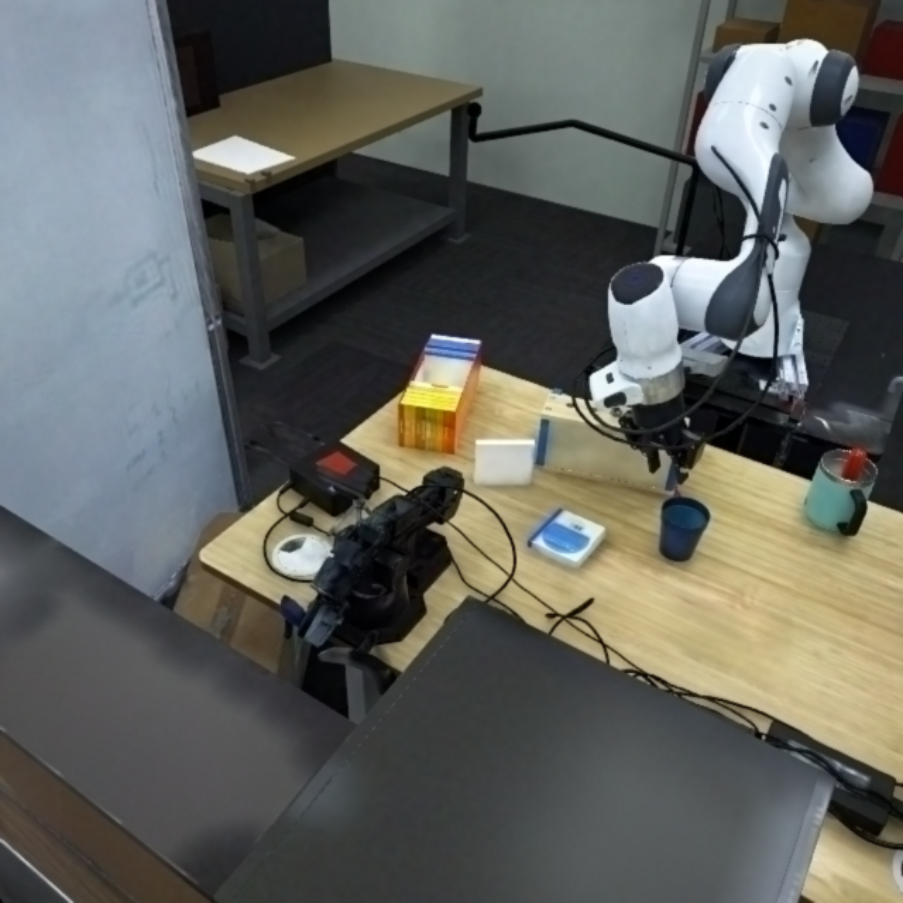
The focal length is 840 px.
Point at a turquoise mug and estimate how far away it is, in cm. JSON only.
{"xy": [833, 501], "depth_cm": 136.6}
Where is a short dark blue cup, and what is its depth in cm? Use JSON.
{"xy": [690, 518], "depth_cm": 134.9}
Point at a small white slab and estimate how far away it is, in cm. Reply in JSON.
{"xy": [493, 466], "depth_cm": 145.0}
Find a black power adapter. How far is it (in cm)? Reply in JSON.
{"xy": [851, 769], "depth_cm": 102.2}
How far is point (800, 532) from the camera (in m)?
1.40
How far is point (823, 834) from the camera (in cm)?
98.4
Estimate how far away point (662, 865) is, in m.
0.53
